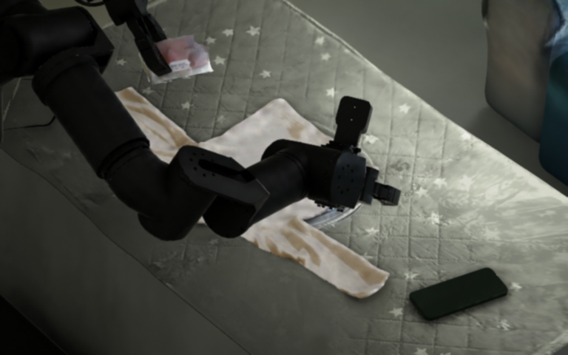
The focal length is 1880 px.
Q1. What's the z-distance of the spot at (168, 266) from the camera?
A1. ~3.12 meters

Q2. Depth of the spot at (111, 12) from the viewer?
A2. ~3.30 meters

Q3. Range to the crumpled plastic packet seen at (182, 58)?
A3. ~3.39 meters

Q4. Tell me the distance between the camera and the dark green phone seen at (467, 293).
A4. ~3.07 meters

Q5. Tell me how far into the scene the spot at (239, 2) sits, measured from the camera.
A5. ~3.71 meters

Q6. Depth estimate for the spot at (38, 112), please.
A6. ~3.43 meters

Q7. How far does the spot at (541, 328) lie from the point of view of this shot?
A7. ~3.03 meters

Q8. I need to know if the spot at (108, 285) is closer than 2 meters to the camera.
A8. No

